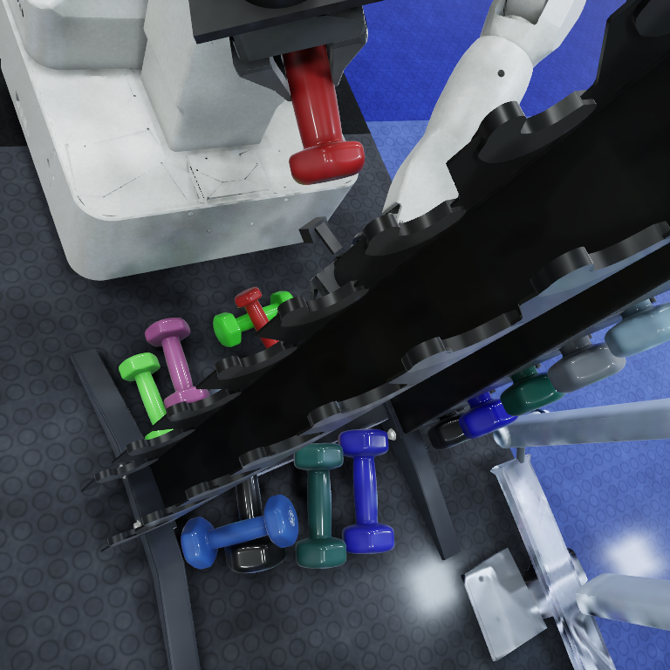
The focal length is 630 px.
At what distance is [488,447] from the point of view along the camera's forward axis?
4.339 ft

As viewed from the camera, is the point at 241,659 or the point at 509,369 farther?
the point at 241,659

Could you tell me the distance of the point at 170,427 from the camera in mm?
771

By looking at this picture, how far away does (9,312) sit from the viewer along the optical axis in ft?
3.43

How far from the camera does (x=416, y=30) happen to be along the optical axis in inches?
71.03

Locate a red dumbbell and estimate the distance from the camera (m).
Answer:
(309, 79), 0.400 m

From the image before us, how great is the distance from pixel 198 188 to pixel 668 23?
2.568 ft

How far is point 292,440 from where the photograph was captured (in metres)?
0.61

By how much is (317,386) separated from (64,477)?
0.55m

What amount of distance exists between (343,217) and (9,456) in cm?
82.0

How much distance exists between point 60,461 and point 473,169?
0.84m

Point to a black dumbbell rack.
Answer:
[523, 258]

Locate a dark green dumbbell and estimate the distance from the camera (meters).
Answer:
(320, 548), 1.004 meters

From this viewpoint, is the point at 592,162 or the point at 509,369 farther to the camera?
the point at 509,369

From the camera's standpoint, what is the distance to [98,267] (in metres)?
1.03

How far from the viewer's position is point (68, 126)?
3.106 ft

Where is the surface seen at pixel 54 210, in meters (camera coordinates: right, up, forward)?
(-0.465, 0.206, 1.047)

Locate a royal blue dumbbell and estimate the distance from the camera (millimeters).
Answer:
[365, 447], 1076 millimeters

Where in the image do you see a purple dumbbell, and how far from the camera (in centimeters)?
(180,370), 106.8 centimeters

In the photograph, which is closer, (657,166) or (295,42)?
(295,42)

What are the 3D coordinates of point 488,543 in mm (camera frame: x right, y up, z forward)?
(300, -407, 1231)

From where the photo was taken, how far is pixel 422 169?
84.4 cm
